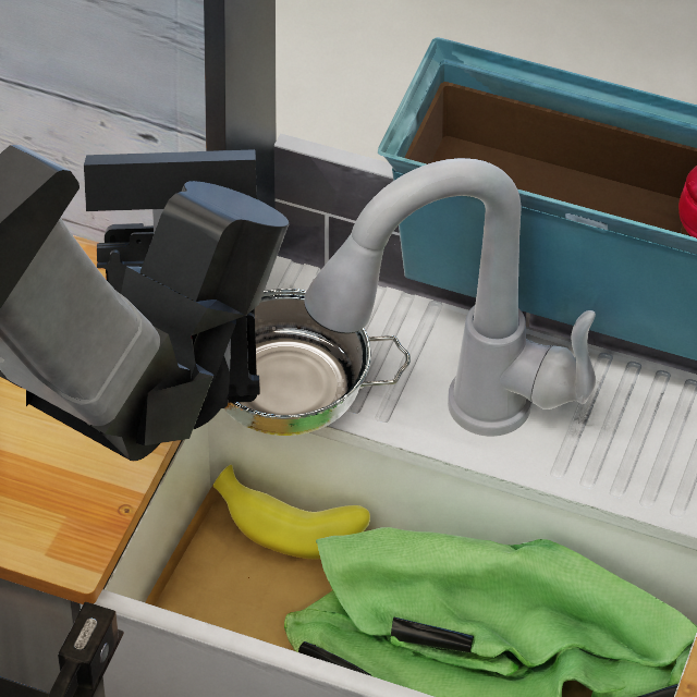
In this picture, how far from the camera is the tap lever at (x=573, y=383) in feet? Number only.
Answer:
5.1
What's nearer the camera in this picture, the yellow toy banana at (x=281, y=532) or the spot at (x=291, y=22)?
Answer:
yellow toy banana at (x=281, y=532)
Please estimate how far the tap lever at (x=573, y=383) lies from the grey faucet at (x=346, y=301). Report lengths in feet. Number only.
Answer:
0.5
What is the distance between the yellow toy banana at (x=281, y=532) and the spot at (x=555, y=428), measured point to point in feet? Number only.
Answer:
0.6
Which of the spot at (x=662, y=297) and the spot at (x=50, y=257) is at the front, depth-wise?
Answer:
spot at (x=50, y=257)
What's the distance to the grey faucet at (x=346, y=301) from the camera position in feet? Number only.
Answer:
4.8
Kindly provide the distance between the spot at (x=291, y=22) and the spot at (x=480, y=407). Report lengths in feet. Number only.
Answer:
3.8
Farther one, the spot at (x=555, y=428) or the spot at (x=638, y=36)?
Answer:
spot at (x=638, y=36)
